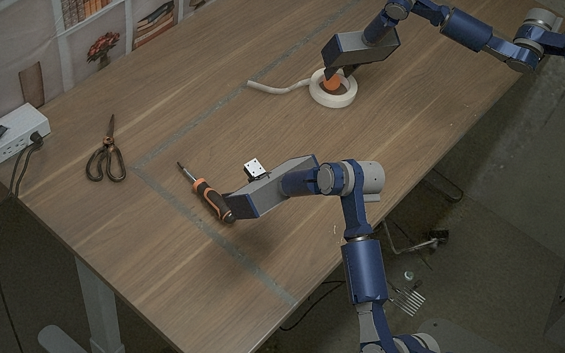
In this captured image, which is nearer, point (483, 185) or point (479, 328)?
point (479, 328)

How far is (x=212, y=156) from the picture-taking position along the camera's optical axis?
1.54m

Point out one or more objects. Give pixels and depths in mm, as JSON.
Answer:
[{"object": "scissors", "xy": [106, 141], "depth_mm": 1511}, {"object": "white power strip", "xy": [23, 128], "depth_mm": 1460}, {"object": "white masking tape", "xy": [313, 80], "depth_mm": 1690}]

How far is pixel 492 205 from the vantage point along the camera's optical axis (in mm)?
2644

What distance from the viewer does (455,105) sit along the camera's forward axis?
173.5 centimetres

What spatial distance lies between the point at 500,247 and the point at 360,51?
1.34 meters

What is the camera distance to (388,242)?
251.0 centimetres

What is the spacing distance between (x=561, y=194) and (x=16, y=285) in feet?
6.08

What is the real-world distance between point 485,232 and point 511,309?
0.32 m

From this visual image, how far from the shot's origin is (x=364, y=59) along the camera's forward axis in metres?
1.57

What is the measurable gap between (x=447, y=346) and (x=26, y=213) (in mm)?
1467

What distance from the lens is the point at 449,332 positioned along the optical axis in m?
1.91

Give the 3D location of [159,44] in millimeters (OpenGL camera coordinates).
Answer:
(-309, 330, -1736)

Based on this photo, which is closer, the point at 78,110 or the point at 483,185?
the point at 78,110

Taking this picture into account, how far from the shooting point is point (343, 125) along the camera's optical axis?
1.65m

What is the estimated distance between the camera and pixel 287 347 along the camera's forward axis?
2.21 meters

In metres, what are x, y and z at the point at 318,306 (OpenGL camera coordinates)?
(0.121, -0.435, -2.318)

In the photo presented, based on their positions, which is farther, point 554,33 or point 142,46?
point 142,46
